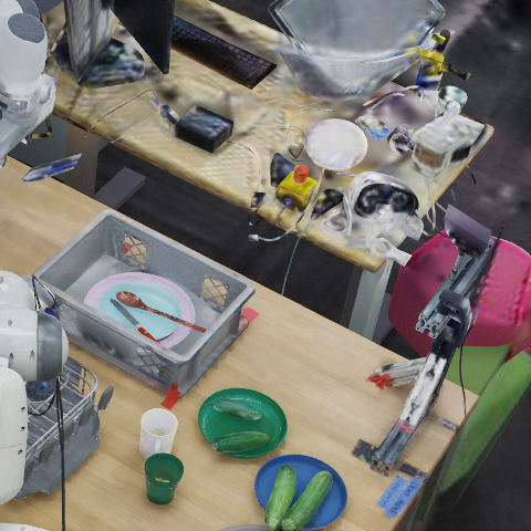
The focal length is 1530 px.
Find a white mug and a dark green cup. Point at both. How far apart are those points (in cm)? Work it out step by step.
White mug: at (149, 423), depth: about 306.7 cm
Dark green cup: at (156, 492), depth: about 294.3 cm
Difference across the image: about 12.2 cm
Depth difference = 306.7 - 294.3 = 12.4 cm
Distance = sqrt(difference across the image^2 + depth difference^2) = sqrt(12.2^2 + 12.4^2) = 17.4 cm
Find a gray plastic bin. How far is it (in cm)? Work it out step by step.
Pixel: (61, 271)
Opposite edges: (55, 253), (227, 348)
Span in pixels = sqrt((227 - 55)^2 + (348 - 253)^2) = 196 px
Real span: about 42.3 cm
Depth = focal length * real span / span in pixels = 1530 * 42.3 / 196 = 330.2 cm
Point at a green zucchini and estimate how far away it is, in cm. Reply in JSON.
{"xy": [277, 513], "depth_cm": 291.1}
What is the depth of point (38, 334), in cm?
233.9
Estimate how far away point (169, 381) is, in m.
3.178
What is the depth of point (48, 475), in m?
2.975
